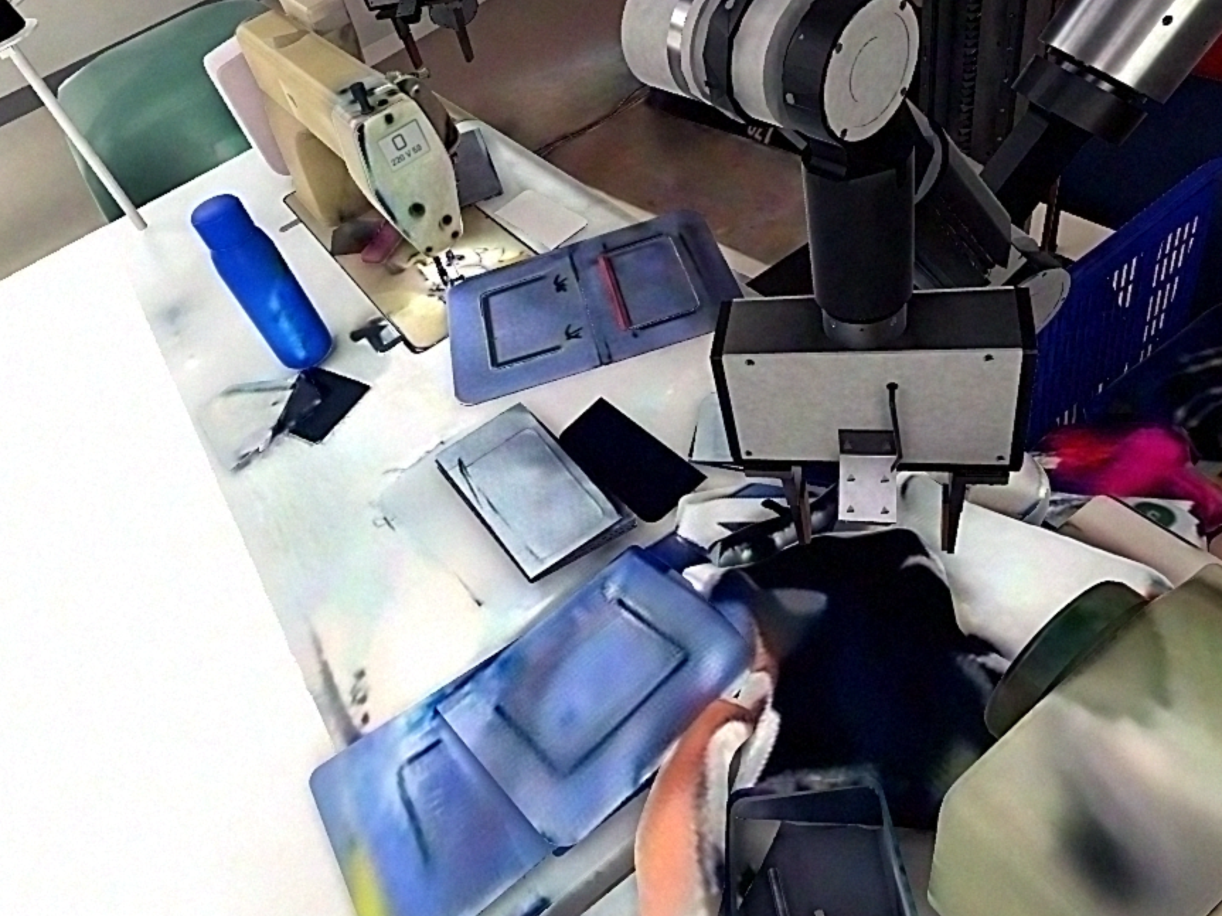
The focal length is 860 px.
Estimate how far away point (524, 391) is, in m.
0.819
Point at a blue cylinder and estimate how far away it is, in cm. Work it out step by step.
Position in the image: (257, 259)
Edge pixels: (207, 199), (316, 363)
Size in the image = √((316 - 207)² + (363 - 199)²) = 197 px
True size ≈ 19.7 cm
Distance = focal length × true size / size in the image = 860 × 19.7 / 197 = 86.0 cm
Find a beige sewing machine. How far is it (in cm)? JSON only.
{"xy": [402, 160], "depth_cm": 82.4}
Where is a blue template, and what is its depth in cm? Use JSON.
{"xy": [408, 816], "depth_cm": 56.1}
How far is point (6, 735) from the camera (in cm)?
69.8
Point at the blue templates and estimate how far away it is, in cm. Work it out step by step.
Position in the image: (653, 629)
Edge pixels: (497, 782), (710, 604)
Size in the image = √((710 - 497)² + (782 - 604)²) = 278 px
True size ≈ 18.3 cm
Distance = focal length × true size / size in the image = 860 × 18.3 / 278 = 56.6 cm
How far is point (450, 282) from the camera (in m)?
0.949
